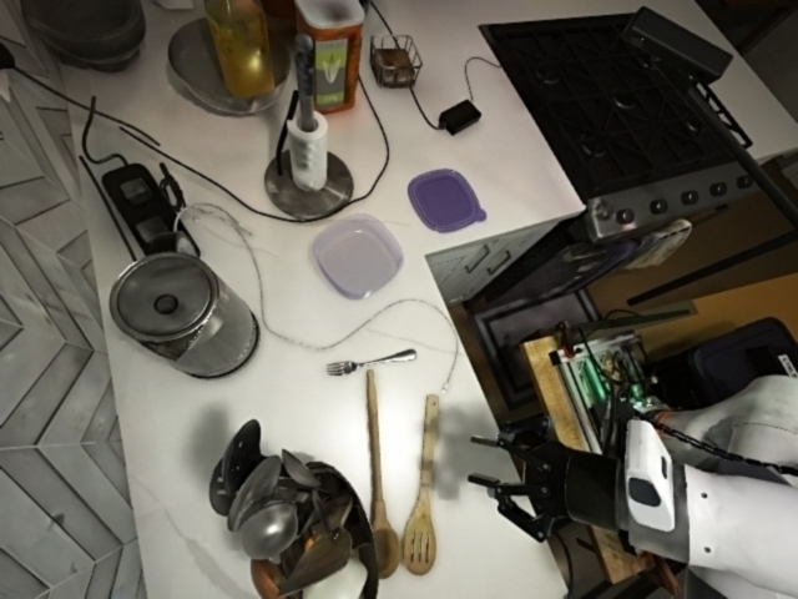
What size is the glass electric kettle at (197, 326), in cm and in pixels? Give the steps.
Actual size ≈ 22.5 cm
Opposite edges: (133, 262), (236, 365)
Apparent size = √((236 − 133)² + (365 − 262)²) = 146 px
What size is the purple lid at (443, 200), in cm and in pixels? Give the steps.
Actual size ≈ 17.2 cm
Opposite edges: (427, 172), (460, 229)
Apparent size = √((460 − 427)² + (229 − 172)²) = 66 px
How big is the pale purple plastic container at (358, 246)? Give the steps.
Actual size ≈ 17.3 cm
Opposite edges: (336, 222), (380, 288)
Apparent size = √((380 − 336)² + (288 − 222)²) = 79 px
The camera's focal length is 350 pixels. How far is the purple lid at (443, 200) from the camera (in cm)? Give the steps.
Depth = focal length × actual size ÷ apparent size = 350 × 17.2 ÷ 66 = 91.2 cm
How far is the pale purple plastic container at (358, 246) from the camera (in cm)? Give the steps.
Depth = focal length × actual size ÷ apparent size = 350 × 17.3 ÷ 79 = 76.6 cm
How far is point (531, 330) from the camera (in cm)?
184.8
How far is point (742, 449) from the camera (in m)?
0.59
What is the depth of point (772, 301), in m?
1.23
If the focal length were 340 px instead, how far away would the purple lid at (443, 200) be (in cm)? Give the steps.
Depth = focal length × actual size ÷ apparent size = 340 × 17.2 ÷ 66 = 88.6 cm
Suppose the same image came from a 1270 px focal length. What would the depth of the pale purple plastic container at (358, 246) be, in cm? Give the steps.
Depth = focal length × actual size ÷ apparent size = 1270 × 17.3 ÷ 79 = 278.1 cm
